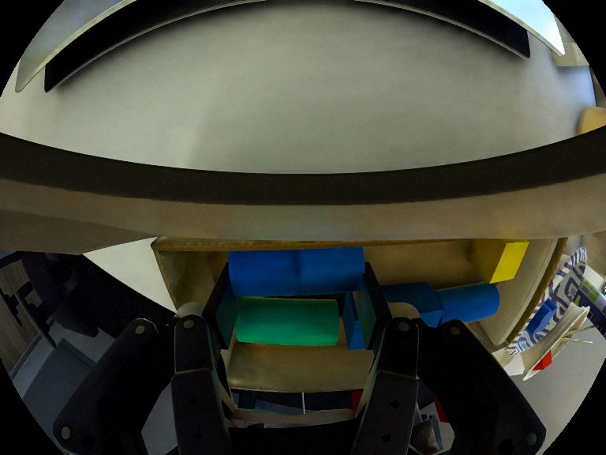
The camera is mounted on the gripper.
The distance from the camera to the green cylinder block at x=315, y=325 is 118 mm.
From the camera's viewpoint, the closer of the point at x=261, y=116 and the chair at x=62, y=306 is the point at x=261, y=116.
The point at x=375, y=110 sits 98 mm from the camera.
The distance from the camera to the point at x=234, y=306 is 96 mm.
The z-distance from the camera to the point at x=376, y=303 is 79 mm.
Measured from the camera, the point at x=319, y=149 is 107 mm away.
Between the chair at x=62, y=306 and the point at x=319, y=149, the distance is 1162 mm.
